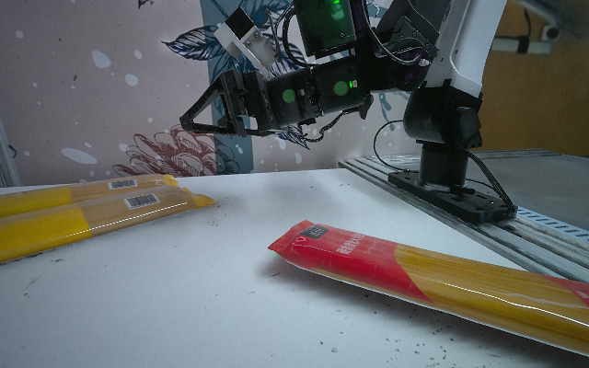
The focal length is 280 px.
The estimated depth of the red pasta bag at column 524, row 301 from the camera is 172 millimeters.
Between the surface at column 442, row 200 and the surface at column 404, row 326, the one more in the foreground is the surface at column 404, row 326.
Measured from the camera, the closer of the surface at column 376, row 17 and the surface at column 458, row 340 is the surface at column 458, row 340.
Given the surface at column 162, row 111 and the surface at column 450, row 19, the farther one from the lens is the surface at column 162, row 111.
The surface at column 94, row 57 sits 545 millimeters from the camera.
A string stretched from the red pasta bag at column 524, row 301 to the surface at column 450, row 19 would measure 366 millimeters.
